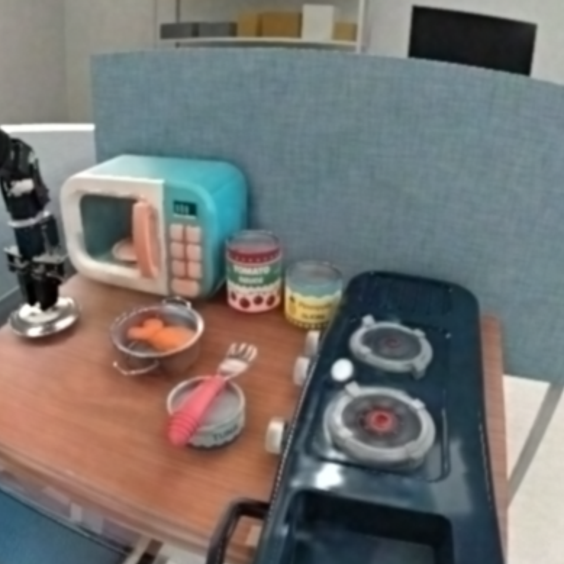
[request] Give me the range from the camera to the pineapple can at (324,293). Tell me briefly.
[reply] Looks like 54.1 centimetres.
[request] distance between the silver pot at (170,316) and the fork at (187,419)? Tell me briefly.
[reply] Roughly 19.5 centimetres in a straight line.
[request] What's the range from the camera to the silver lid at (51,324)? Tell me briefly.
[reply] Close to 52.3 centimetres.
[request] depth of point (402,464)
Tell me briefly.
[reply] 32.9 centimetres or so.
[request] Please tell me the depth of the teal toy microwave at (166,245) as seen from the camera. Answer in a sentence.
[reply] I'd estimate 58.1 centimetres.
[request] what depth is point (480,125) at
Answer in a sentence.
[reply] Its depth is about 51.0 centimetres.
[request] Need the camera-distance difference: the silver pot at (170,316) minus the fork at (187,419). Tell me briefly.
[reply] Close to 17.6 centimetres.
